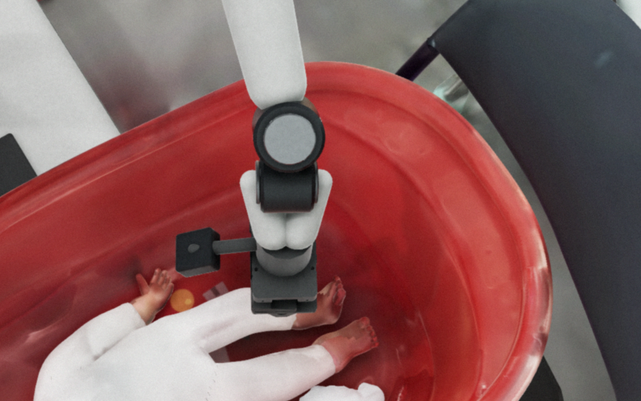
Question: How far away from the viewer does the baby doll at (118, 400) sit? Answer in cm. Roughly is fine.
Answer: 106

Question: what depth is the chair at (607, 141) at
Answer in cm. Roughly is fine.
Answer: 94

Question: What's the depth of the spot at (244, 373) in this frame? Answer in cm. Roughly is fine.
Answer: 108

